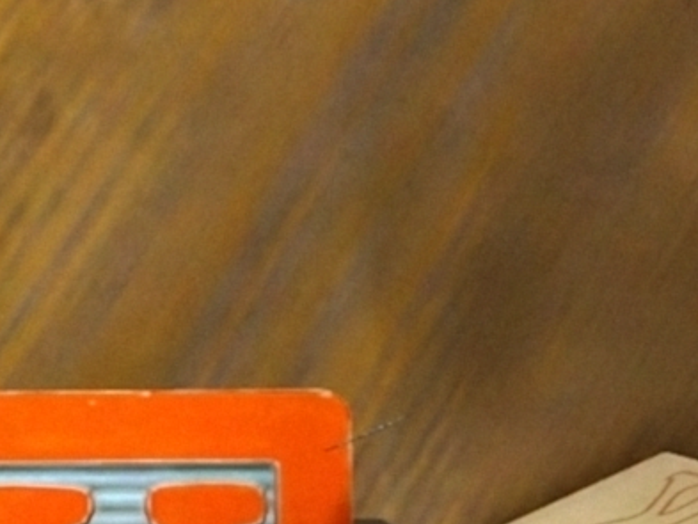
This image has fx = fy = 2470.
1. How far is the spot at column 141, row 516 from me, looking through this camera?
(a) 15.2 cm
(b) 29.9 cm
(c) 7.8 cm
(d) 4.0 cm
(a)
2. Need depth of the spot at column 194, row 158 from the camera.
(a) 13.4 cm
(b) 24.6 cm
(b)
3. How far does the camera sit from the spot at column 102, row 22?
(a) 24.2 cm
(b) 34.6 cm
(a)
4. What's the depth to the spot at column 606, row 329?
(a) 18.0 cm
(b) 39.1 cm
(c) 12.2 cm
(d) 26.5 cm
(d)
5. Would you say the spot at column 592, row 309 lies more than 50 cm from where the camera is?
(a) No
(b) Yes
(a)
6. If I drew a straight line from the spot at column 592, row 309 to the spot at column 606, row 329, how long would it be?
0.3 cm
